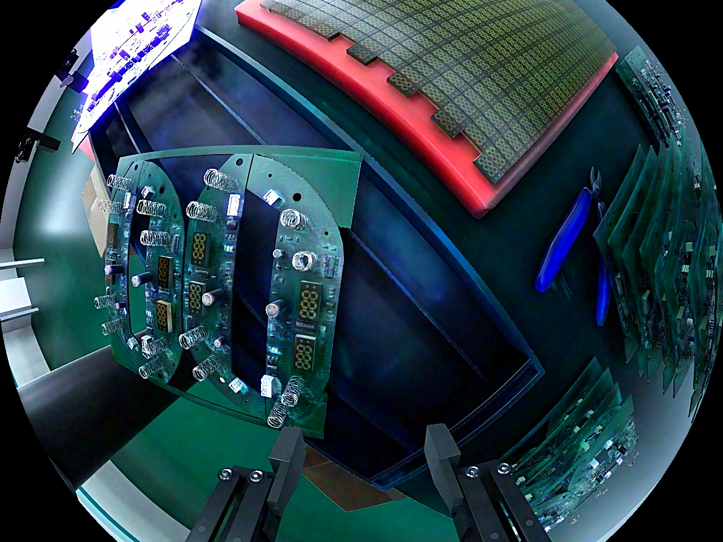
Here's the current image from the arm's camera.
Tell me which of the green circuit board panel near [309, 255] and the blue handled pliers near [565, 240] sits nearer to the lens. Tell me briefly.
Pretty sure it's the green circuit board panel.
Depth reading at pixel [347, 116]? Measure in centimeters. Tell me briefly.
About 15.3 cm.
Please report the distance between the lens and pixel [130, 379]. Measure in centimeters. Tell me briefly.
Looks like 20.1 cm.
